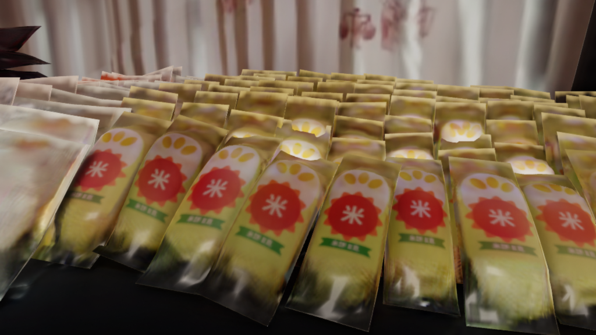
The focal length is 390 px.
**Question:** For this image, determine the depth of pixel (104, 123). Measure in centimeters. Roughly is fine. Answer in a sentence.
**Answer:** Pixel (104, 123) has a depth from the camera of 28 centimeters.

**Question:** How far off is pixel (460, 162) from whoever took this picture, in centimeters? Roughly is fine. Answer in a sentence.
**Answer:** From where the picture was taken, pixel (460, 162) is about 25 centimeters away.

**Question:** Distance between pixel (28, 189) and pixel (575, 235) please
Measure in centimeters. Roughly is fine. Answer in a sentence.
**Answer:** Measured in 3D, the distance from pixel (28, 189) to pixel (575, 235) is 29 centimeters.

